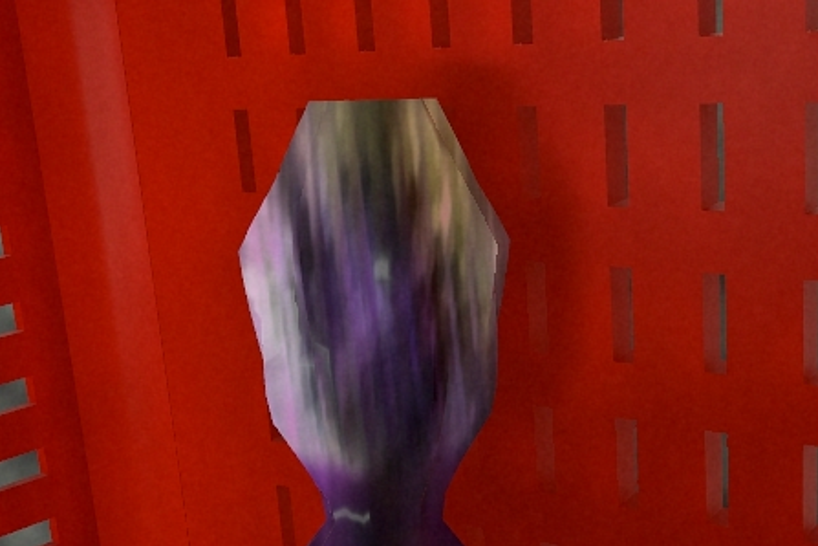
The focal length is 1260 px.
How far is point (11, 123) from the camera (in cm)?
11.7
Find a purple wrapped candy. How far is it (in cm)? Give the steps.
Position in the image: (376, 266)
Opposite edges: (265, 383), (495, 378)
Span in pixels = √((495 - 265)² + (383 - 378)²) = 230 px
Real span ≈ 1.6 cm
Depth = focal length · real span / span in pixels = 1260 · 1.6 / 230 = 8.8 cm
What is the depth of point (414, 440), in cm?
8.6
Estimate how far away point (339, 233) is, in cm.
8.3
